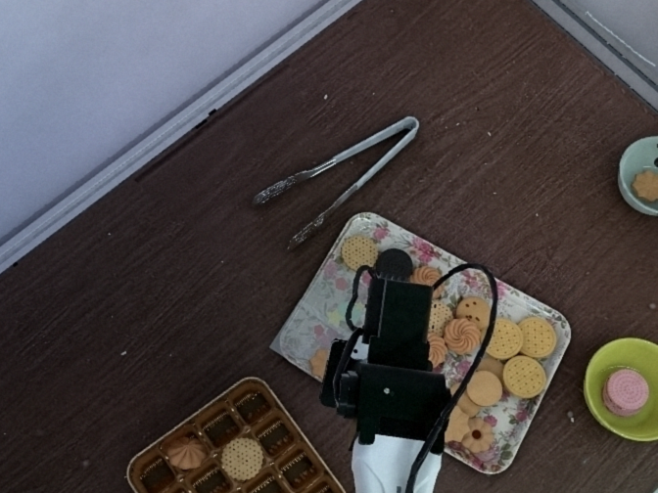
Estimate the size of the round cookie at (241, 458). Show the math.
Actual span ~ 4.7 cm
Edge pixels: (223, 449), (261, 468)
Apparent span = sqrt((261 - 223)**2 + (468 - 449)**2) = 42 px
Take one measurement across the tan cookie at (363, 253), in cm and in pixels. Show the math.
Actual span ~ 4.7 cm
Edge pixels: (340, 253), (377, 253)
Apparent span = 377 - 340 = 37 px
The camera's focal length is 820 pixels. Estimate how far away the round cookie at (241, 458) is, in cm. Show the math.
Depth = focal length * actual span / apparent span = 820 * 4.7 / 42 = 91.8 cm
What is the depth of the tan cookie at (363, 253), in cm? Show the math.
Depth = focal length * actual span / apparent span = 820 * 4.7 / 37 = 104.2 cm
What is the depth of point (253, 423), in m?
0.94
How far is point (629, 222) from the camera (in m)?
1.04
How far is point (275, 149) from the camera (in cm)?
106.9
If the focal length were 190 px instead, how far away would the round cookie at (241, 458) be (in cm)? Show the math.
Depth = focal length * actual span / apparent span = 190 * 4.7 / 42 = 21.3 cm
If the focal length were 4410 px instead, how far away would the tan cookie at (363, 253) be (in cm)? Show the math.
Depth = focal length * actual span / apparent span = 4410 * 4.7 / 37 = 560.2 cm
